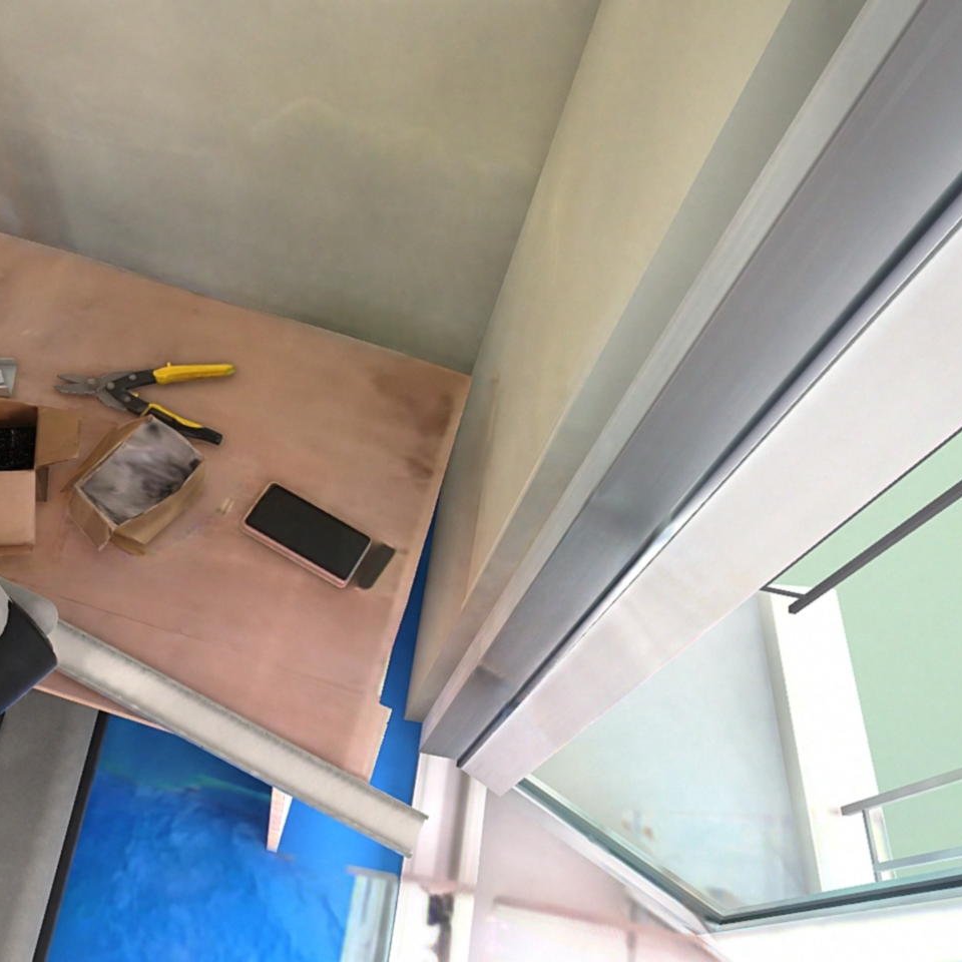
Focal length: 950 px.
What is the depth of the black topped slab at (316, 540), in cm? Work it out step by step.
True size ≈ 15.9 cm
Edge pixels: (253, 503), (358, 564)
Size in the image = √((358 - 253)² + (564 - 503)²) = 121 px
Distance from the camera = focal length × true size / size in the image = 950 × 15.9 / 121 = 124.8 cm
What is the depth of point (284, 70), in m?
1.387
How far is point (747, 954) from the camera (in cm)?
163.3
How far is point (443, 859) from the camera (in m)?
1.728
